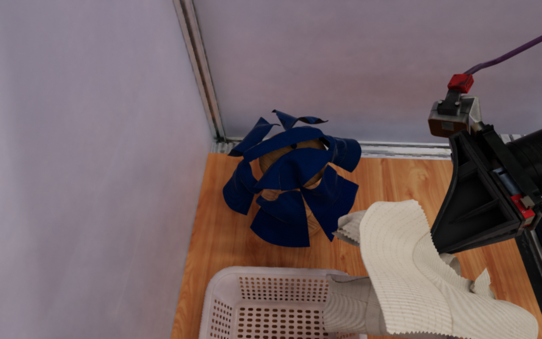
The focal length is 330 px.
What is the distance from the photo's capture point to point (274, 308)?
2.093 feet

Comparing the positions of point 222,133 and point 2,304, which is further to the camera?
point 222,133

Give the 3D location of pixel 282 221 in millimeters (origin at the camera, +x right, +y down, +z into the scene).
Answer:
(20, 94, 594)

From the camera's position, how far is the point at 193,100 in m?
0.724

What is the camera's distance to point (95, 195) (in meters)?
0.372

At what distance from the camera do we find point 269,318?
0.628m

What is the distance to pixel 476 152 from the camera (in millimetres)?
310

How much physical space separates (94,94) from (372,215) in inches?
12.63

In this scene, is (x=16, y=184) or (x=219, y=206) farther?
(x=219, y=206)

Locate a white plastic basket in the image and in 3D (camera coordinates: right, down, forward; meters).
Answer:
[219, 291], at (-0.091, 0.218, 0.585)

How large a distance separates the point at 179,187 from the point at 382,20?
50.5cm

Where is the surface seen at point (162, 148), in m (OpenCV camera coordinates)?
(-0.187, -0.036, 0.561)

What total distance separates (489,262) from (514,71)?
40.6 centimetres

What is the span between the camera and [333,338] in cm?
60.4

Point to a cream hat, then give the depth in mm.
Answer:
[400,277], 198 mm

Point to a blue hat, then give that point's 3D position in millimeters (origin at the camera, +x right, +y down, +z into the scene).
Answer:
[286, 174], at (25, 9, 540)

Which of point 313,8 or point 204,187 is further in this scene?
point 204,187

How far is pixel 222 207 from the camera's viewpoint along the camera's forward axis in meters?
0.769

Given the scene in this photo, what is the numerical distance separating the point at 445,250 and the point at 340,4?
18.64 inches

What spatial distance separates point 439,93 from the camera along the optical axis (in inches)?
29.70
